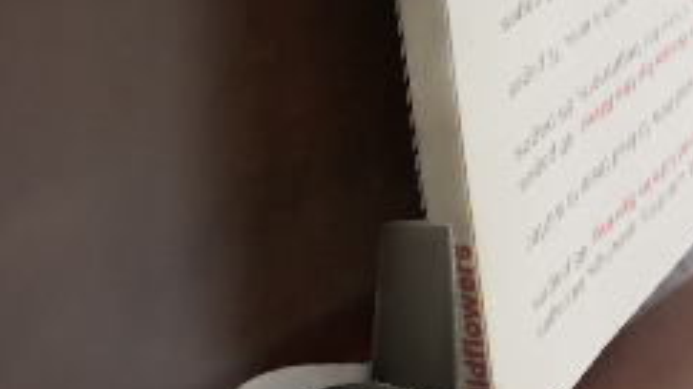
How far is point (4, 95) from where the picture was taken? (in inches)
6.5
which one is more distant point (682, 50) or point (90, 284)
point (682, 50)
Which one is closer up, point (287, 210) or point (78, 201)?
point (78, 201)
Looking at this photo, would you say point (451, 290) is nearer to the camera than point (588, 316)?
Yes
